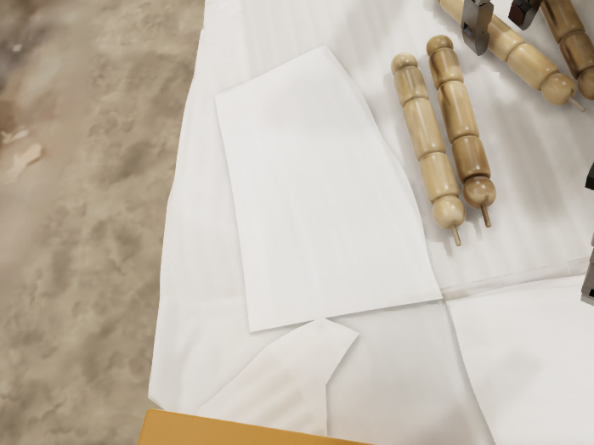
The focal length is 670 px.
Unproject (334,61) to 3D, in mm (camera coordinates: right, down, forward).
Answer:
(66, -285, 1172)

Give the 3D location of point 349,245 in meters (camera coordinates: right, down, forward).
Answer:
(0.080, 0.034, 1.021)

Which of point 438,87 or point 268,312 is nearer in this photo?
point 268,312

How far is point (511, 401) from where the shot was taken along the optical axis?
87.7 cm

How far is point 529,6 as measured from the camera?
1.06m

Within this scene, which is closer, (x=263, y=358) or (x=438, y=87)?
(x=263, y=358)

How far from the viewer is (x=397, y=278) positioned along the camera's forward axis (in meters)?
0.98

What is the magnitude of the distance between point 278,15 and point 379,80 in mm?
260

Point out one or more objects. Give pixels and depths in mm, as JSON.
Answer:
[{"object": "white foam sheet", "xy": [318, 224], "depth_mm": 1048}, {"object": "light brown wooden spindle", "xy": [507, 47], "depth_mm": 1070}]

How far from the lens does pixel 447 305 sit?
0.95 metres

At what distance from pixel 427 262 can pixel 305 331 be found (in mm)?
201

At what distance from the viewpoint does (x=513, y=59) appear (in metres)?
1.06

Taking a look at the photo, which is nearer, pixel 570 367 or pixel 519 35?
pixel 570 367

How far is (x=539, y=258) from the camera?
96.0 centimetres

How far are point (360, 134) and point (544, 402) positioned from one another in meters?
0.48

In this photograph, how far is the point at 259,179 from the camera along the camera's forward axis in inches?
43.61

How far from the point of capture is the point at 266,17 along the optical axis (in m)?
1.27

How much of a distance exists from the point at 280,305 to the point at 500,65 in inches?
21.14
